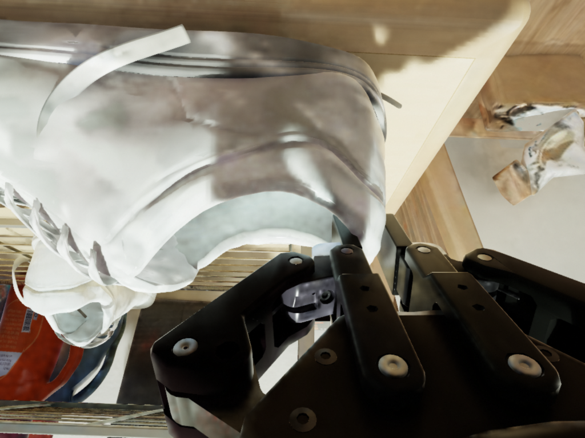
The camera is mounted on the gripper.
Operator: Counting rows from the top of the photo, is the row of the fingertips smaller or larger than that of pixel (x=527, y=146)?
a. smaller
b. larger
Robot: b. larger
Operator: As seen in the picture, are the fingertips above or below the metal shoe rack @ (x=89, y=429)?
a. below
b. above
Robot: b. above
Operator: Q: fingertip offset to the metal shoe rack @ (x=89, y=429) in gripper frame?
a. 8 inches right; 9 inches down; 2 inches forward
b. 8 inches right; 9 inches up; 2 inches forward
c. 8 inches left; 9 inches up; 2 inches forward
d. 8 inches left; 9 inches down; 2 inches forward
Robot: d. 8 inches left; 9 inches down; 2 inches forward
